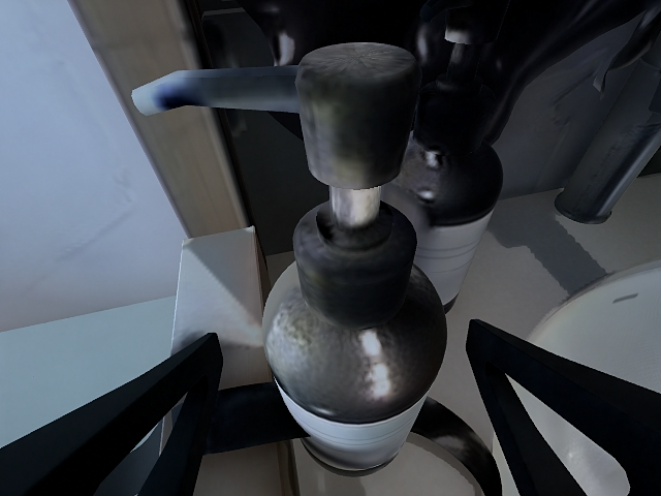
what correction lines the end effector up with the chrome tap near (x=624, y=127)? horizontal and vertical
Reply in plain English. 19.8 cm to the right and 5.9 cm up.
How do I reposition the tool tip sideways and up or down so it's aimed at the surface at (x=8, y=411)? Reply in plain English. 27.9 cm to the left and 16.6 cm down in the gripper's own frame.
Looking at the gripper, is the surface at (x=441, y=430) off to its left or its right? Reply in plain English. For the surface at (x=441, y=430), it's right.
I need the offset from my fingertips to the surface at (x=447, y=23) along my own left/right, up/down and forward/back axes. Reply in plain English. The surface at (x=447, y=23) is 3.8 cm to the right, 10.3 cm up and 4.7 cm forward.
How far is the chrome tap near (x=624, y=127) from me, looking through this camera? Reply in plain English. Somewhere near 22.1 cm.
